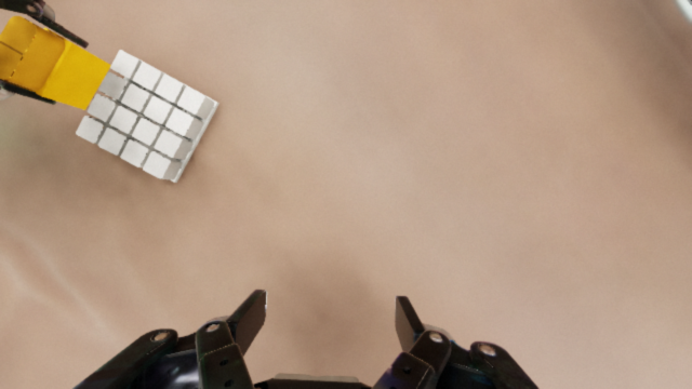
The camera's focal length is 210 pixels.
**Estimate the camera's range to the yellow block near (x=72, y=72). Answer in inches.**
8.7

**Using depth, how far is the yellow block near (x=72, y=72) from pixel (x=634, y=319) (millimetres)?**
795

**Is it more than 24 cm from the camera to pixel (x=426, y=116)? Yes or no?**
Yes

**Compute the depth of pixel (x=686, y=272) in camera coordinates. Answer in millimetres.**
313

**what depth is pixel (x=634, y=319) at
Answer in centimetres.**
31.3

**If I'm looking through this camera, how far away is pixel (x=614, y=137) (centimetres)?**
30.7

